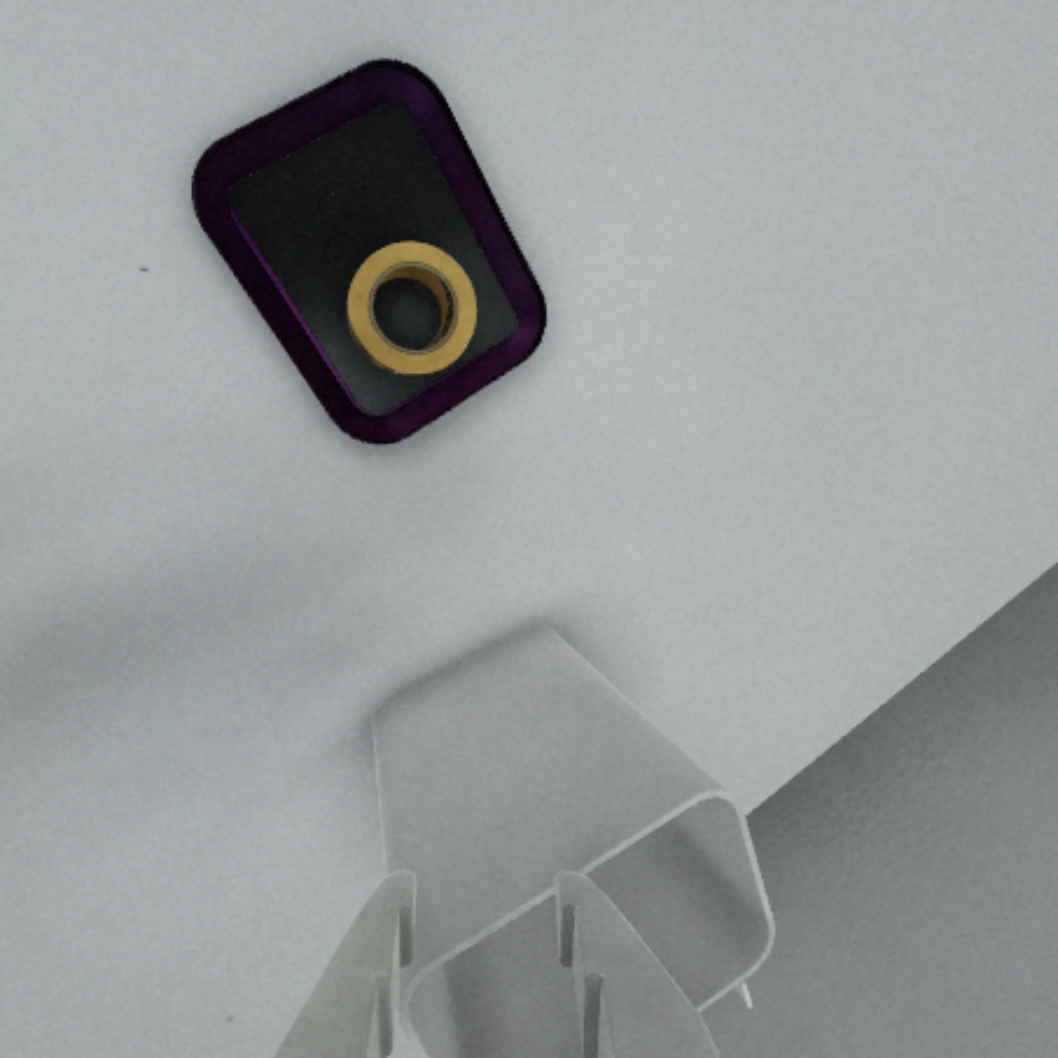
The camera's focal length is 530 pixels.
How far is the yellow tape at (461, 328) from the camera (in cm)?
16.7
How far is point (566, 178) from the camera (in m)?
0.20
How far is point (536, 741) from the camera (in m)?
0.16
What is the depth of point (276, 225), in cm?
17.2
